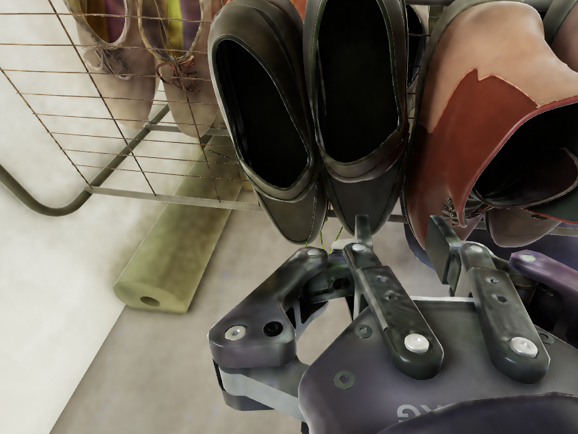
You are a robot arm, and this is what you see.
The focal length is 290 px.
* **TCP to the dark loafer at (337, 46) along tool axis:** 6.0 inches
* **in-plane offset from the tool axis to the dark loafer at (337, 46):** 1.5 inches to the left and 4.3 inches up
* **left/right shift for the reddish-brown shoe at (479, 54):** 2.3 inches to the right
* **depth at the reddish-brown shoe at (479, 54):** 7.8 inches
* **gripper-frame vertical shift to the reddish-brown shoe at (479, 54):** 3.8 inches up
